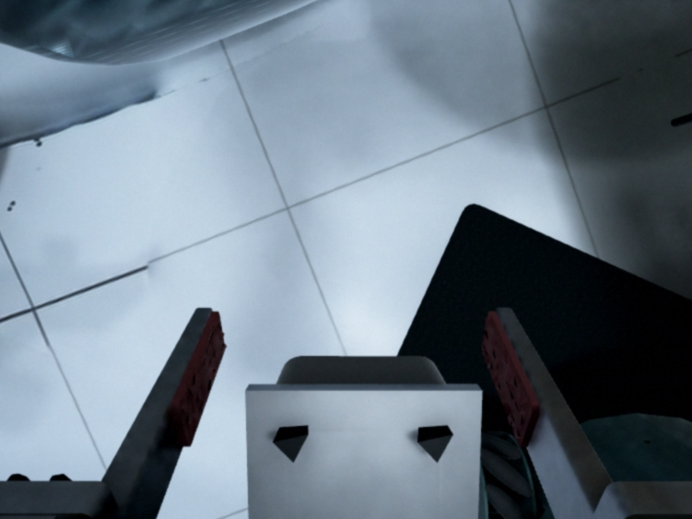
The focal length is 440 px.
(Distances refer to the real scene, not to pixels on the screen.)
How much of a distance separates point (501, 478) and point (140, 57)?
635 millimetres

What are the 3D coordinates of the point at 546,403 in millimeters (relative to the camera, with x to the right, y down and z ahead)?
(50, 36, 109)

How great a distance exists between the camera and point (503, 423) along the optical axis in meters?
0.67

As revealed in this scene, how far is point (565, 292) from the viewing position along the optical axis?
652 millimetres

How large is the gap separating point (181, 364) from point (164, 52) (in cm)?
48.6

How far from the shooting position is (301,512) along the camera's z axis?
52mm

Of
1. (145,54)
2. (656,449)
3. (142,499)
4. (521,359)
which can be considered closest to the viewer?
(142,499)

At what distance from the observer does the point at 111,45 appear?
420 mm

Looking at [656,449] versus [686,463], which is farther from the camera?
[656,449]

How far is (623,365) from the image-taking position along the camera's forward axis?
66.0cm

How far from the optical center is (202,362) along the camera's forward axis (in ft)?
0.42

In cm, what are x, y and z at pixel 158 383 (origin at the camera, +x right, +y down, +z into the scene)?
(-4.9, 3.2, 11.6)

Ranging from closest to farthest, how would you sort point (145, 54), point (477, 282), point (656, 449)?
point (145, 54), point (656, 449), point (477, 282)

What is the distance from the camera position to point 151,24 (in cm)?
40.8

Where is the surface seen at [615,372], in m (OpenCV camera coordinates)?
(0.403, 0.170, 0.661)

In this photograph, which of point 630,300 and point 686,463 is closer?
point 686,463

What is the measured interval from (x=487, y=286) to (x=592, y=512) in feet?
1.92

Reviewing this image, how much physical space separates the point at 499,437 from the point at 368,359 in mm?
610

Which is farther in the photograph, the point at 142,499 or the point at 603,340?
the point at 603,340

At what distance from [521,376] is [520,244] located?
1.869 ft

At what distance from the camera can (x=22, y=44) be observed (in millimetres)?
371

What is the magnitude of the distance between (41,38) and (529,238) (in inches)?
23.95

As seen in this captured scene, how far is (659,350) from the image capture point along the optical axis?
659 mm
